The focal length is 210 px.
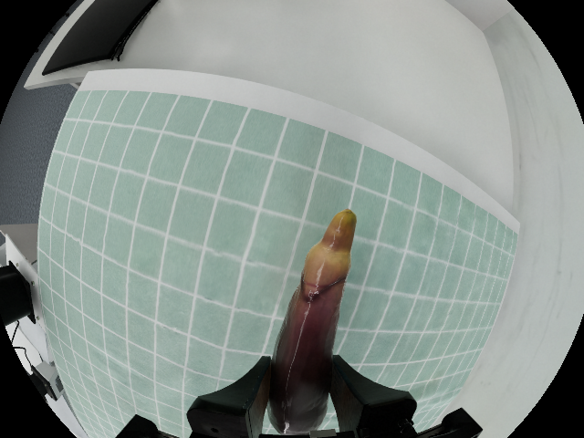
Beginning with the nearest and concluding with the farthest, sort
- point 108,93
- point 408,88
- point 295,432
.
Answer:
point 295,432 < point 108,93 < point 408,88

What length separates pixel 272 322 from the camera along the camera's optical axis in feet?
0.61

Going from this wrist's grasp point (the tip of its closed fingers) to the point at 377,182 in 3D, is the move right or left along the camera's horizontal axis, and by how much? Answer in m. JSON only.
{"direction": "right", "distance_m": 0.081}

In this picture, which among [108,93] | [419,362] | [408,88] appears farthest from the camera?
[408,88]

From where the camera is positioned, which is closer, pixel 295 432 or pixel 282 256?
pixel 295 432

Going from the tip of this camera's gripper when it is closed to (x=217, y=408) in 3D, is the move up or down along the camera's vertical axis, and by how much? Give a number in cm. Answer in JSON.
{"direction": "up", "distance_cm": 3.2}

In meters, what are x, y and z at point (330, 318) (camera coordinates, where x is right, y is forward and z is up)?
(0.019, 0.096, -0.049)

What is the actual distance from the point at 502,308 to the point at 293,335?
45.8 cm

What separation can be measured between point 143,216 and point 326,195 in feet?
0.57

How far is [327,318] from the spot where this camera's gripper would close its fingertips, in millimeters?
56

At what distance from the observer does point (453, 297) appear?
0.706ft

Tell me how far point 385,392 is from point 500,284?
382mm

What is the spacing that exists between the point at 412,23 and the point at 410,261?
1.478ft

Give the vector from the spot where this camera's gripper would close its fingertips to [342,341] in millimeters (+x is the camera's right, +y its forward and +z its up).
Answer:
(50, 77, -32)

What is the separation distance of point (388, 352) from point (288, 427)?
17.0cm

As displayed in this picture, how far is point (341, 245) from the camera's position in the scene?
0.10 meters

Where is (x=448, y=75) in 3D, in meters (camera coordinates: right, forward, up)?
(0.287, 0.247, 0.263)

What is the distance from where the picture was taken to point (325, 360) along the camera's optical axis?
0.10 metres

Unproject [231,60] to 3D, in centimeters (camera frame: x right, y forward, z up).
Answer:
(-7.5, 20.2, 19.5)

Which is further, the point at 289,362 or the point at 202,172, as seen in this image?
the point at 202,172

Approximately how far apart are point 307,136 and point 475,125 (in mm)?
341

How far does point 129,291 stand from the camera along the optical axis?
0.17 m

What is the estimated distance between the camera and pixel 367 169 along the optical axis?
19.5 cm

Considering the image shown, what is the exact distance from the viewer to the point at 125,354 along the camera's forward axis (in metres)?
0.16

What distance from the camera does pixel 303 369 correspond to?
0.299 feet

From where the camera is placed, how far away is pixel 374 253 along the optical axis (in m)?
0.20
